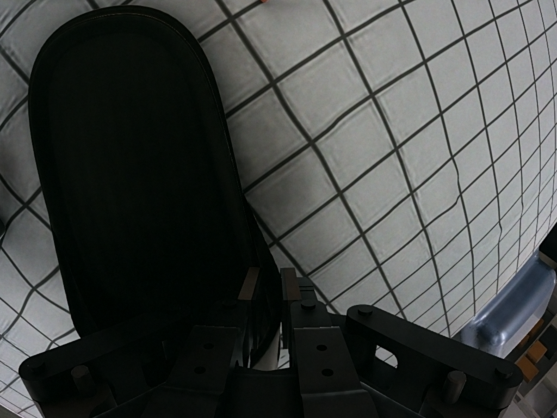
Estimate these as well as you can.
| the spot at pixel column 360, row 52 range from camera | 13.3 cm |
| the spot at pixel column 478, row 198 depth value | 21.1 cm |
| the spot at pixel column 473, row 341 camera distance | 49.1 cm |
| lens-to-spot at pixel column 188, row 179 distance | 12.2 cm |
